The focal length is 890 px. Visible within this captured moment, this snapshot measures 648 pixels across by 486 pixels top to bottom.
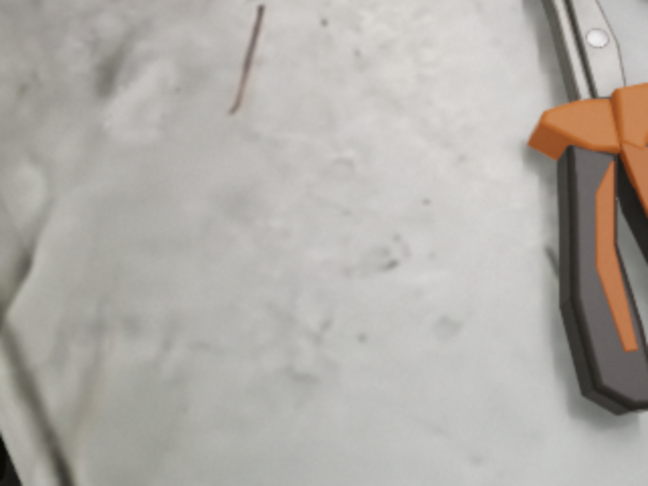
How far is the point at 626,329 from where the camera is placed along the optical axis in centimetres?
27.2

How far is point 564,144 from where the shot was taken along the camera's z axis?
295mm

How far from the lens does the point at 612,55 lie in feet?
1.00

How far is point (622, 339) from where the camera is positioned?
0.888ft
